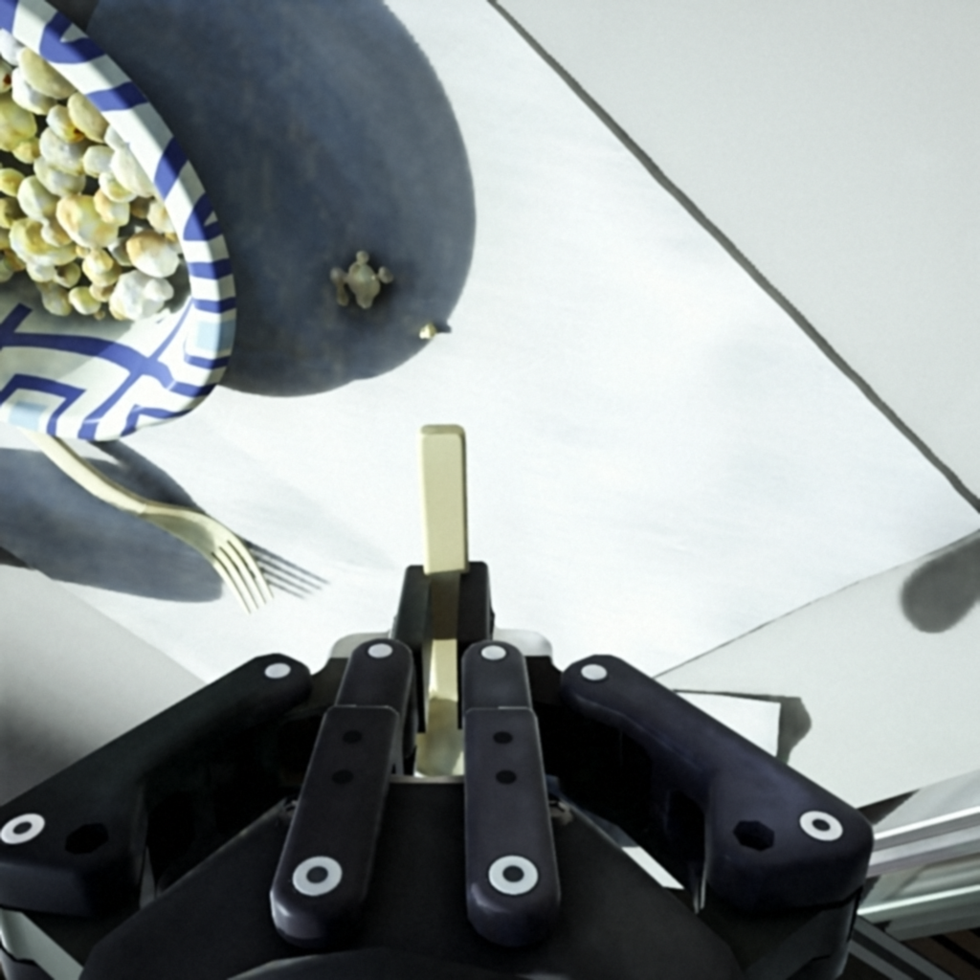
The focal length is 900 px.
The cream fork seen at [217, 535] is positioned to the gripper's left.
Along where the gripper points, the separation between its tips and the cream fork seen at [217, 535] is 5.8 in.
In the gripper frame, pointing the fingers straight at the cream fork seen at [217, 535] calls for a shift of 4.0 in to the left and 2.1 in down.
